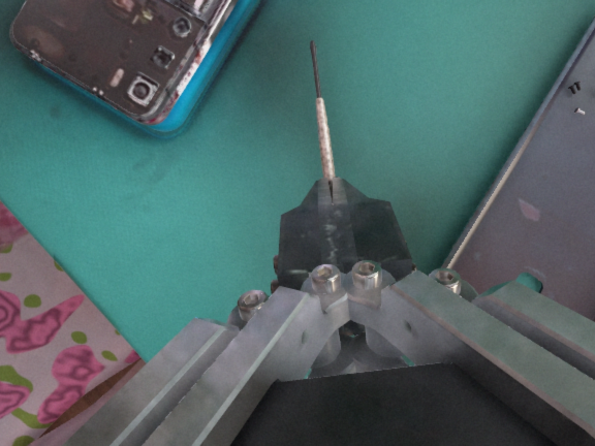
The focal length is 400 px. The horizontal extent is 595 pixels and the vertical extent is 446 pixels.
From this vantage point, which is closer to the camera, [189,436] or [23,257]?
[189,436]

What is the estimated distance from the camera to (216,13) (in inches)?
6.51

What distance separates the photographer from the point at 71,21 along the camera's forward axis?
0.549 feet

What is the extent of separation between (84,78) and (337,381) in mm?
166

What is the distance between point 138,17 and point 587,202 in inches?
8.15

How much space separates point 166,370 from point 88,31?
6.48 inches

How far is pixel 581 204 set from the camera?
170 millimetres

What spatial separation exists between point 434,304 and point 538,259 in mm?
148

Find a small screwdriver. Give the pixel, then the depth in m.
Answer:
(326, 146), 0.133 m

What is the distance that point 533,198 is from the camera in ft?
0.562

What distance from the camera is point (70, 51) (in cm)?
16.7

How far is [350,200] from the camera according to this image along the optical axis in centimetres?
10.5

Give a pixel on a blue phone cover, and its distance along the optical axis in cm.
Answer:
(199,76), 17.5 cm

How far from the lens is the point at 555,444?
0.041m

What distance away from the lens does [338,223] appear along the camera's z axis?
0.093m

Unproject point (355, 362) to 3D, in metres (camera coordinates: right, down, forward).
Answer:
(0.012, 0.027, 0.077)

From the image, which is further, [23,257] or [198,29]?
[23,257]

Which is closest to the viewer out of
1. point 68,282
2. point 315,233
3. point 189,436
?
point 189,436

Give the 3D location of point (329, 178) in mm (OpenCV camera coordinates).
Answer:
(11, -15, 132)
